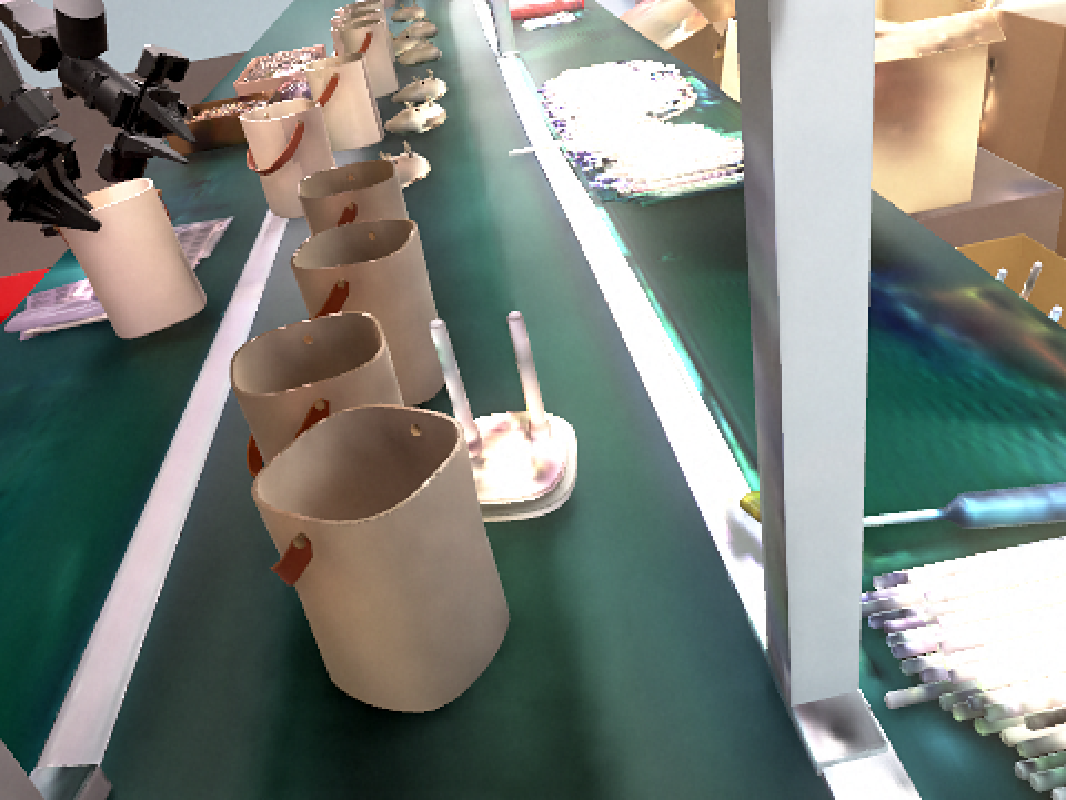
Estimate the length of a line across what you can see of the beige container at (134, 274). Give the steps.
Real size ≈ 17.6 cm
Edges: (100, 190), (158, 331)
Size in the image = √((158 - 100)² + (331 - 190)²) = 152 px
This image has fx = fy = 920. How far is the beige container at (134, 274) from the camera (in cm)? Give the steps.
Distance from the camera = focal length × real size / size in the image = 920 × 17.6 / 152 = 106.5 cm
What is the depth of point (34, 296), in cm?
121.7
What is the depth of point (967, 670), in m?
0.477
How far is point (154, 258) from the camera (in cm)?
98.2
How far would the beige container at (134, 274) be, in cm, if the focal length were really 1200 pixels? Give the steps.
Distance from the camera = focal length × real size / size in the image = 1200 × 17.6 / 152 = 138.9 cm
